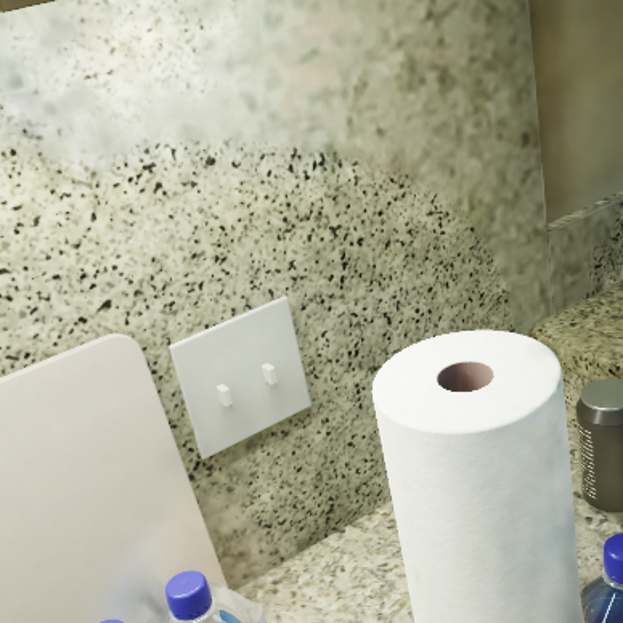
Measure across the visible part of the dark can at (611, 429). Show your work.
True size ≈ 13.0 cm
Edges: (609, 379), (616, 513)
Size in the image = sqrt((616 - 609)^2 + (513 - 379)^2) = 134 px
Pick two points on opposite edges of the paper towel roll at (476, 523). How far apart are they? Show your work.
True size ≈ 12.5 cm
Edges: (398, 535), (572, 510)
Size in the image = sqrt((572 - 398)^2 + (535 - 510)^2) = 176 px
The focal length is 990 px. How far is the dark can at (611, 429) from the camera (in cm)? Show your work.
Depth = focal length * true size / size in the image = 990 * 13.0 / 134 = 96.0 cm
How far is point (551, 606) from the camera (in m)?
0.710
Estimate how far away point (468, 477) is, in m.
0.642
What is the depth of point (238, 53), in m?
0.785
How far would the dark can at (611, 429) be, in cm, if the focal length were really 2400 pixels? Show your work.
Depth = focal length * true size / size in the image = 2400 * 13.0 / 134 = 232.8 cm
